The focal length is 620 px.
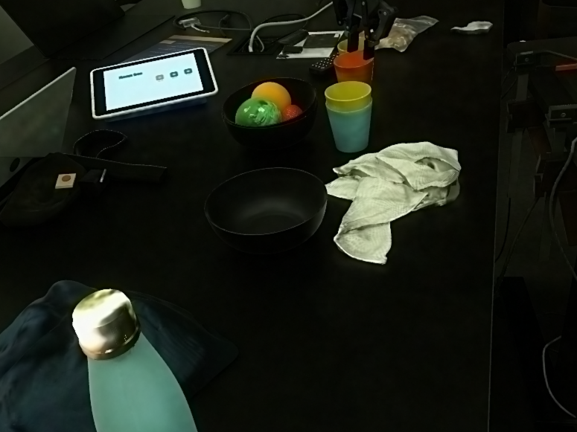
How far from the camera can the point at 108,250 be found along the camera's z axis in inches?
35.54

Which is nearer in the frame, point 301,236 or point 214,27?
point 301,236

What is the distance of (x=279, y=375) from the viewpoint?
2.189 feet

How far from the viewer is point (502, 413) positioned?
1.46 meters

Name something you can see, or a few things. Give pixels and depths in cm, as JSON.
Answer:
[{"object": "teal bottle", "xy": [123, 398], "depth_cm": 41.2}, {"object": "yellow cup", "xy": [345, 96], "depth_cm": 107.2}, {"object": "white cloth", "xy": [378, 179], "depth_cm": 93.0}, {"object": "black pouch", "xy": [84, 176], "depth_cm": 103.5}]

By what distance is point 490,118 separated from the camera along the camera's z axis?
3.662 feet

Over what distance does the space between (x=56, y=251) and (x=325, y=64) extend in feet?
2.48

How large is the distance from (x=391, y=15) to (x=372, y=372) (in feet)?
2.03

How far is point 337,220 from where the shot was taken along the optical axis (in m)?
0.90

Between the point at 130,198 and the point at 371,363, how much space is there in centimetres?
53.2

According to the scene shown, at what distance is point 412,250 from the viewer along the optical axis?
0.82 m

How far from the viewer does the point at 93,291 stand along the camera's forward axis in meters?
0.67

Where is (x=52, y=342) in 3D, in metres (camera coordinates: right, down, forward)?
(-0.231, 0.124, 0.598)

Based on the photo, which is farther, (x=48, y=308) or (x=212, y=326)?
(x=212, y=326)

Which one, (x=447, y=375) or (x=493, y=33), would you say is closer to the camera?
(x=447, y=375)

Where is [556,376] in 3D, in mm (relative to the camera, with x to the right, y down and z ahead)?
(581, 349, 1347)

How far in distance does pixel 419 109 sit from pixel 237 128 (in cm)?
36.2

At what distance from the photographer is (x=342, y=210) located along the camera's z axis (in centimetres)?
92.3
